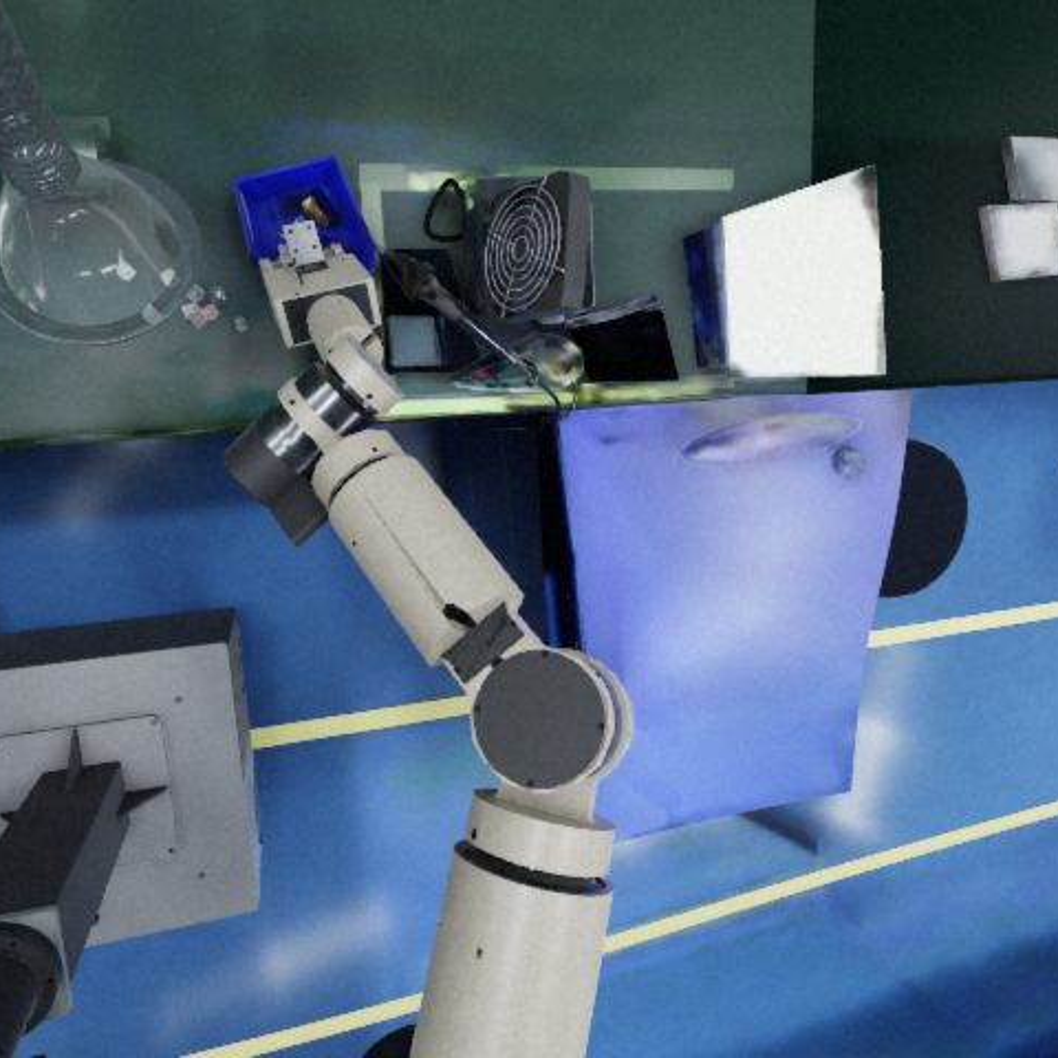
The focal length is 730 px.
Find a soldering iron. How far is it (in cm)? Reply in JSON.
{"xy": [437, 298], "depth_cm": 75.0}
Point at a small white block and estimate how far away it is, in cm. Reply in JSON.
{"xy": [1039, 225], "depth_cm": 98.4}
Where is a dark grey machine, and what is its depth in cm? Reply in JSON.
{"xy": [508, 225], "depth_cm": 71.6}
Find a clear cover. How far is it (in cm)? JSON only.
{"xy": [124, 232], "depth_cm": 57.8}
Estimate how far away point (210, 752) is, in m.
1.252
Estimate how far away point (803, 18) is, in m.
0.877
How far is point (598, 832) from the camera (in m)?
0.411
